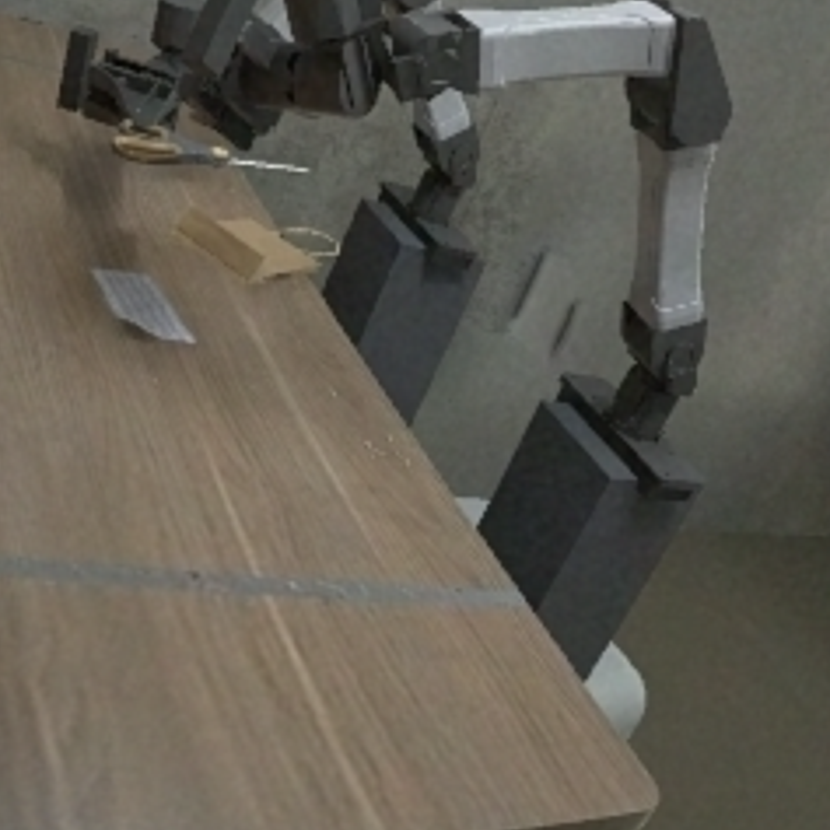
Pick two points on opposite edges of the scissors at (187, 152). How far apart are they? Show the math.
Physical span: about 18.8 cm
Opposite edges: (112, 137), (299, 175)
Span in the image = sqrt((299 - 112)^2 + (175 - 137)^2) = 191 px
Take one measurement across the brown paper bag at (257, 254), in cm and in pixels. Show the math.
Physical span: about 15.8 cm
Opposite edges: (182, 240), (321, 266)
Span in the image = sqrt((321 - 182)^2 + (266 - 240)^2) = 141 px
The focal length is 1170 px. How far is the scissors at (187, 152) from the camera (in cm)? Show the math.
Depth = focal length * physical span / span in the image = 1170 * 18.8 / 191 = 115.2 cm
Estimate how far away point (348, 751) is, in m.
0.638
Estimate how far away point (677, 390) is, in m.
1.173
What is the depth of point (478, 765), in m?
0.676
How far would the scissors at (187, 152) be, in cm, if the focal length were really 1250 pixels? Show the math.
Depth = focal length * physical span / span in the image = 1250 * 18.8 / 191 = 123.0 cm
